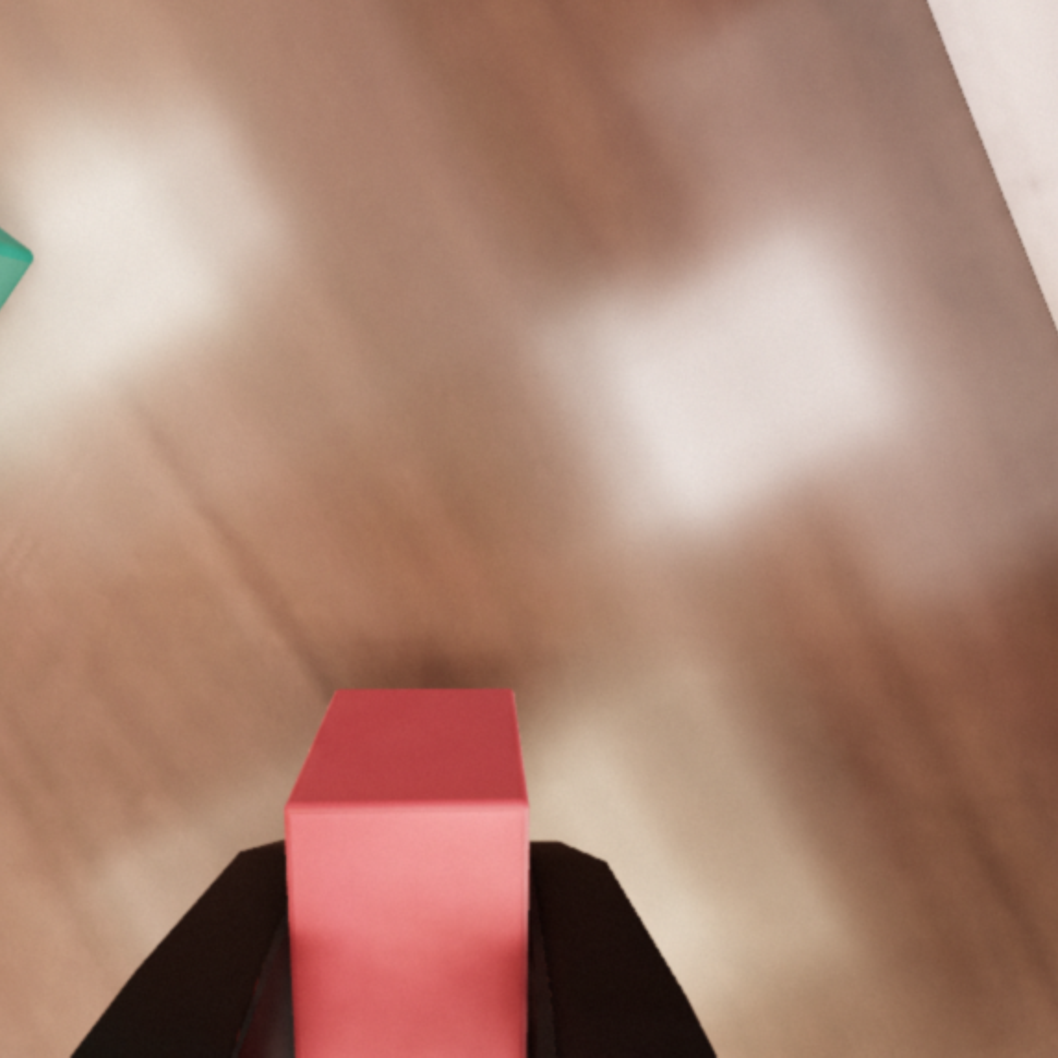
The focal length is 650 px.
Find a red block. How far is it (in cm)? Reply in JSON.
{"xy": [410, 839], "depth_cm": 7.6}
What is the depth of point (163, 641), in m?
0.127
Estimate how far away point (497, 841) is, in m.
0.076
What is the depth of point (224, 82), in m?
0.112
